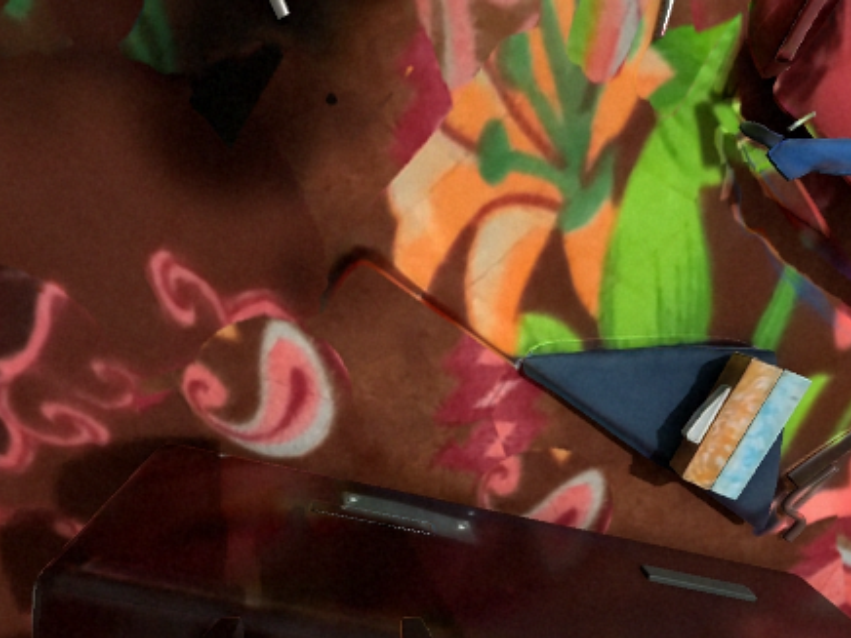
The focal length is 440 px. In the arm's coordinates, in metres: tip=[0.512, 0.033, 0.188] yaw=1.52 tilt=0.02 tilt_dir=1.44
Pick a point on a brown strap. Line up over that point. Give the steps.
Brown strap: at (801, 473)
Where the gripper would land: (352, 387)
Gap right in the picture ≈ 0.244 m
Gap up in the picture ≈ -0.052 m
Picture right, in the arm's axes = (cos(yaw), sin(yaw)) = (cos(1.52), sin(1.52)) = (0.051, 0.999)
Picture up, in the arm's axes = (-sin(yaw), cos(yaw)) = (-0.999, 0.051)
Move = gap right * picture right + gap up * picture up = 0.244 * (0.051, 0.999) + (-0.052) * (-0.999, 0.051) = (0.064, 0.241) m
Goal = tip + move = (0.512, 0.033) + (0.064, 0.241) = (0.576, 0.274) m
Distance to move = sqrt(0.064^2 + 0.241^2) = 0.249 m
Lined up to begin with (within 0.02 m)? 0.249 >= 0.02, so no
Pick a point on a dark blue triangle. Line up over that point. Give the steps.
Dark blue triangle: at (674, 377)
Where the gripper would land: (352, 387)
Gap right in the picture ≈ 0.161 m
Gap up in the picture ≈ 0.006 m
Picture right, in the arm's axes = (cos(yaw), sin(yaw)) = (cos(1.52), sin(1.52)) = (0.051, 0.999)
Picture up, in the arm's axes = (-sin(yaw), cos(yaw)) = (-0.999, 0.051)
Move = gap right * picture right + gap up * picture up = 0.161 * (0.051, 0.999) + 0.006 * (-0.999, 0.051) = (0.002, 0.161) m
Goal = tip + move = (0.512, 0.033) + (0.002, 0.161) = (0.514, 0.194) m
Distance to move = sqrt(0.002^2 + 0.161^2) = 0.161 m
Lined up to begin with (within 0.02 m)? 0.161 >= 0.02, so no
